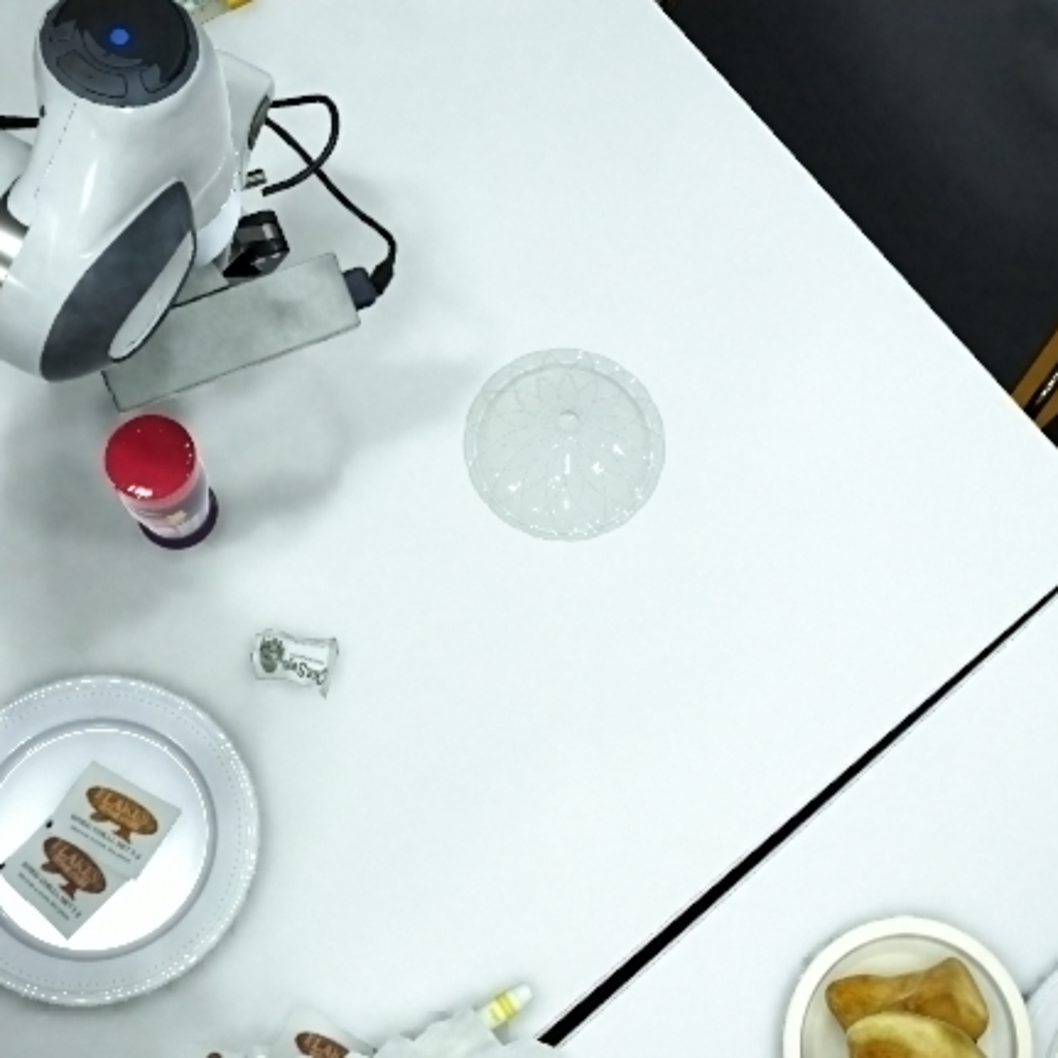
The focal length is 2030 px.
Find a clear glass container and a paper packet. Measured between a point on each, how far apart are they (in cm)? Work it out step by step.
Clear glass container: at (563, 438), depth ≈ 123.6 cm
Paper packet: at (281, 661), depth ≈ 121.4 cm
Offset across the image ≈ 21.5 cm
Depth offset = 123.6 - 121.4 = 2.2 cm
Straight-line distance = √(offset across the image² + depth offset²) = √(21.5² + 2.2²) = 21.6 cm
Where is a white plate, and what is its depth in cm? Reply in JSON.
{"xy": [197, 877], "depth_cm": 118.5}
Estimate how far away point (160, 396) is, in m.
1.048
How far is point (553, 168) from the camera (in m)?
1.326
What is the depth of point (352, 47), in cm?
133.3
